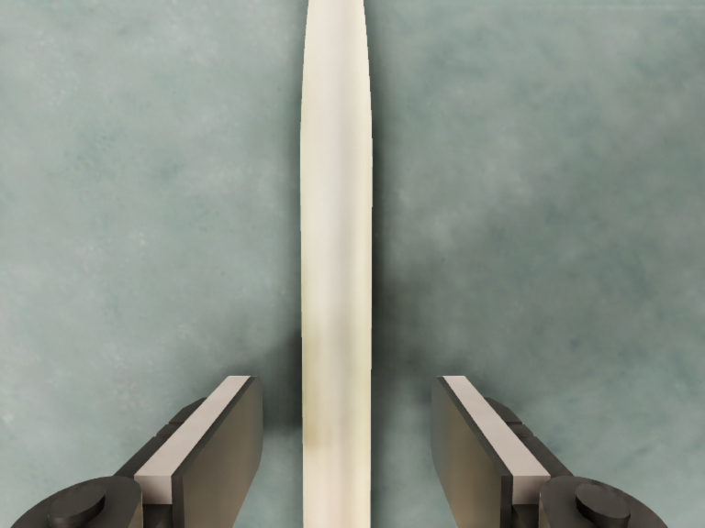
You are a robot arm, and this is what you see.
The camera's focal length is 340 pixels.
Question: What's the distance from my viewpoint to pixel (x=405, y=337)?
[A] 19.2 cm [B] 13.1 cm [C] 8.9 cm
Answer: [C] 8.9 cm

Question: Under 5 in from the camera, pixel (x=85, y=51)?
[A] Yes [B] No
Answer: [A] Yes

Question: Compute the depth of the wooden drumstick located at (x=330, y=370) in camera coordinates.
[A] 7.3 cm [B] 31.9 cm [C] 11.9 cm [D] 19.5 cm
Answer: [A] 7.3 cm

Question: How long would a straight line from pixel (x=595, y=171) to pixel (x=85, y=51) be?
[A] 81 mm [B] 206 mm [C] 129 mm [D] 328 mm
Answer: [C] 129 mm

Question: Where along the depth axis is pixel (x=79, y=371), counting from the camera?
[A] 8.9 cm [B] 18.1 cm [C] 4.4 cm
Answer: [A] 8.9 cm

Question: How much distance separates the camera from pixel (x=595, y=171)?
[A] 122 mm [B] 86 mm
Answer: [B] 86 mm

